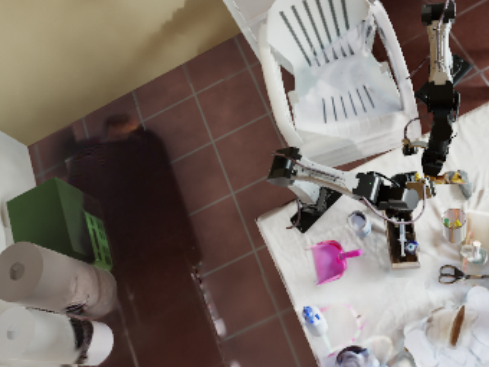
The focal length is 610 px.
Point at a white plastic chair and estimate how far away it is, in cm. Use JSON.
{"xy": [299, 35], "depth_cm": 239.4}
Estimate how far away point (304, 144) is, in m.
2.427
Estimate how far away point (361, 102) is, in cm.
245.9
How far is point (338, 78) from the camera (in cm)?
253.7
